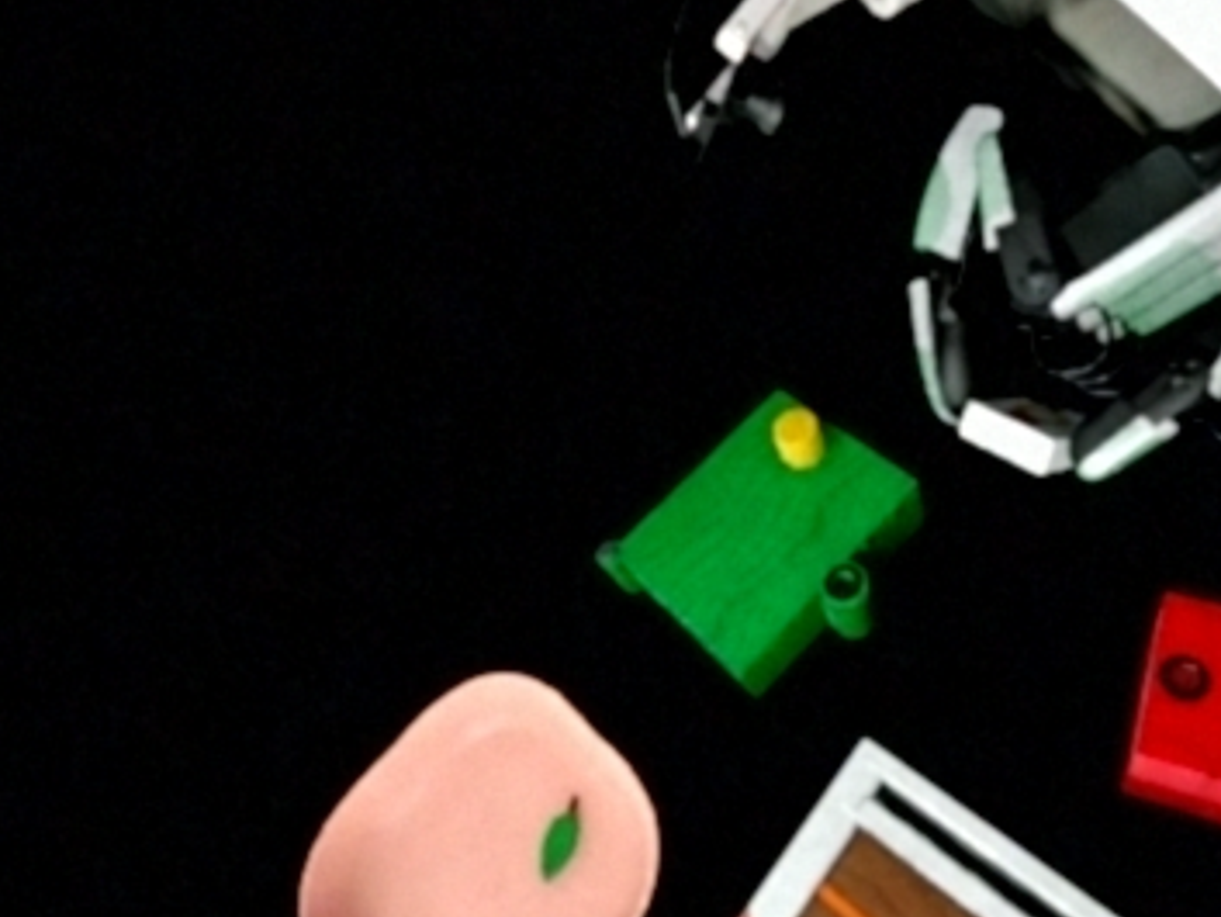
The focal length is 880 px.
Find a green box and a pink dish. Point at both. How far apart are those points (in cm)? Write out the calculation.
Green box: at (731, 572), depth: about 36.6 cm
Pink dish: at (458, 897), depth: about 35.5 cm
Offset across the image: about 17.1 cm
Depth offset = 36.6 - 35.5 = 1.1 cm
Total distance = sqrt(offset across the image^2 + depth offset^2) = sqrt(17.1^2 + 1.1^2) = 17.1 cm
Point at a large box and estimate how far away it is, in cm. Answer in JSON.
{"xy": [990, 877], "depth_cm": 29.8}
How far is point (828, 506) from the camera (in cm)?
37.0
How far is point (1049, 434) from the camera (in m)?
0.286
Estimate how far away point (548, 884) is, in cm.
34.9
